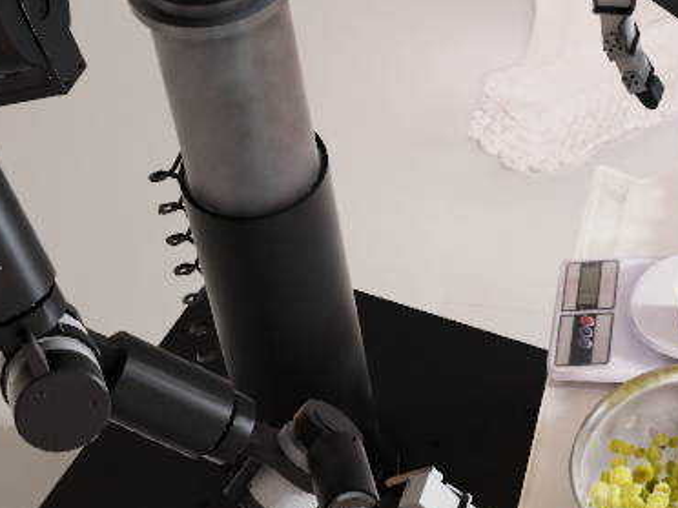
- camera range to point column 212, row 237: 2.3 m
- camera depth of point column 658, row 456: 2.2 m
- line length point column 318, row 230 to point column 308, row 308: 0.1 m
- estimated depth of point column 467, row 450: 2.7 m
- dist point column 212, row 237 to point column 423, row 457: 0.5 m
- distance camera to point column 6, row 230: 1.7 m
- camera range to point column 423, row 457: 2.7 m
